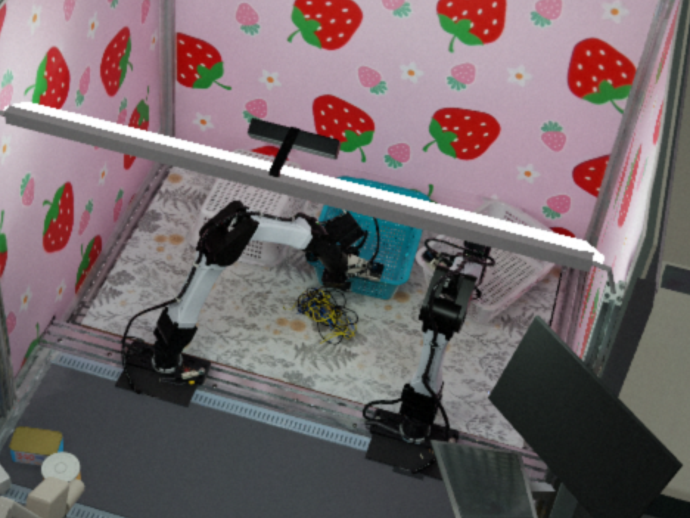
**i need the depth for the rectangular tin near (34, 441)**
Approximately 2.76 metres

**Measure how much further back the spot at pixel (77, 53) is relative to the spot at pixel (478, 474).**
Approximately 0.41 metres

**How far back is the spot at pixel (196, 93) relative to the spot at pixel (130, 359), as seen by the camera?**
Approximately 0.47 metres

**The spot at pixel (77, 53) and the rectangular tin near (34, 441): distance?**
Approximately 0.86 metres

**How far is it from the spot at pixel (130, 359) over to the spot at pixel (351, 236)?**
Approximately 0.60 metres

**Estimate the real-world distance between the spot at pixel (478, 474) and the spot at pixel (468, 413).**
Approximately 0.61 metres

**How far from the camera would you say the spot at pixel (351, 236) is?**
Approximately 2.99 metres

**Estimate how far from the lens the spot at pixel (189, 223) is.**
Approximately 3.36 metres

